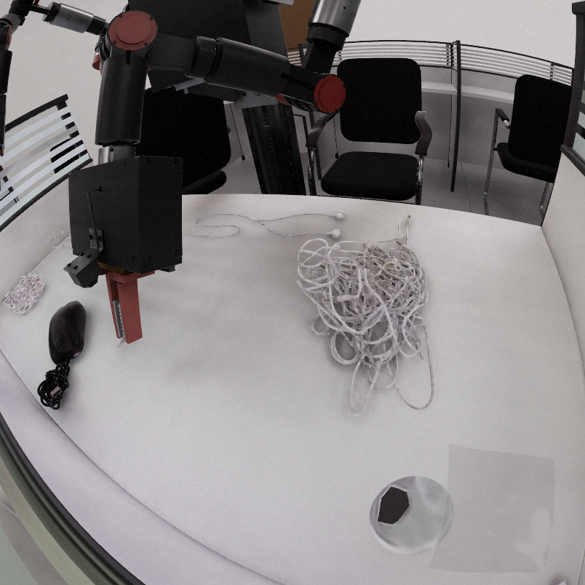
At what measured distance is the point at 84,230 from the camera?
0.24 meters

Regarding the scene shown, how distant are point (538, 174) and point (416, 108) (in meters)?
0.75

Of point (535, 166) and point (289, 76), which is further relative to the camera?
point (535, 166)

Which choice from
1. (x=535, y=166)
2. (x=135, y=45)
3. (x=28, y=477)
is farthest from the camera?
(x=535, y=166)

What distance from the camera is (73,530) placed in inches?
2.79

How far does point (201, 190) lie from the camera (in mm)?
1281

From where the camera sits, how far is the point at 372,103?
4.171 feet

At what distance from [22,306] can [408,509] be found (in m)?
0.68

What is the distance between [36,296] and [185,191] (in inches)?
36.84

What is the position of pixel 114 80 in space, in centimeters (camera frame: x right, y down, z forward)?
(-15.1, -17.8, 17.9)

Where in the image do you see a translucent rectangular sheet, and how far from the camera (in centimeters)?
(479,524), 14.0 centimeters

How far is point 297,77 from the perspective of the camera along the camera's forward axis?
1.062 ft

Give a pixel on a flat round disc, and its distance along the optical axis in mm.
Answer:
(412, 534), 152 mm

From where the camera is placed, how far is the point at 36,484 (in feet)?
0.27

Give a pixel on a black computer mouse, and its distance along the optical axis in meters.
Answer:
[68,346], 0.316 meters

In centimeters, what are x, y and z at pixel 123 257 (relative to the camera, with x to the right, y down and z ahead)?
(-13.4, -2.7, 21.1)

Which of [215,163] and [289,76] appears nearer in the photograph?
[289,76]

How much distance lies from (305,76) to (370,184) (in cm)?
87.4

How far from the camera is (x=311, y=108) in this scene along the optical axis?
383mm

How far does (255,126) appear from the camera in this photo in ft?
2.72
